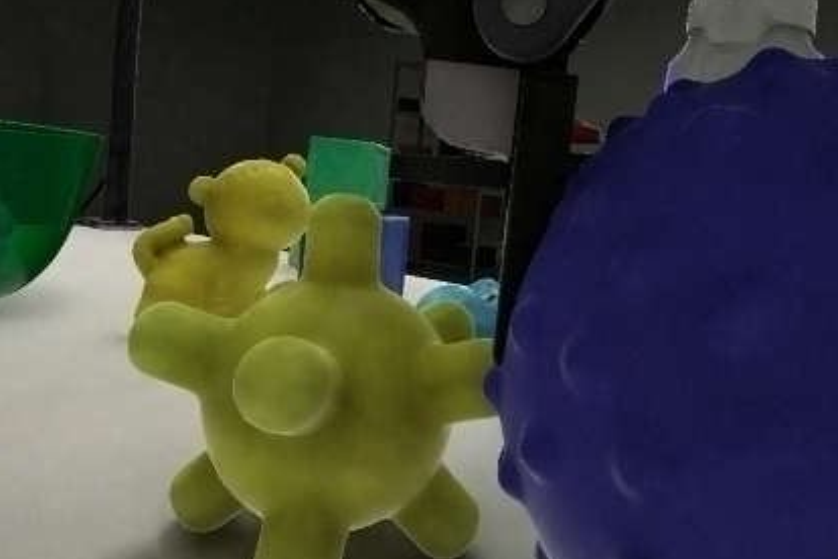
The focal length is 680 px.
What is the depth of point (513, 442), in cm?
8.2
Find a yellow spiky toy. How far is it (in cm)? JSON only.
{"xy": [385, 375], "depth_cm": 11.8}
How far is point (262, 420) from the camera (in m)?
0.098
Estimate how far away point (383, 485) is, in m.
0.119
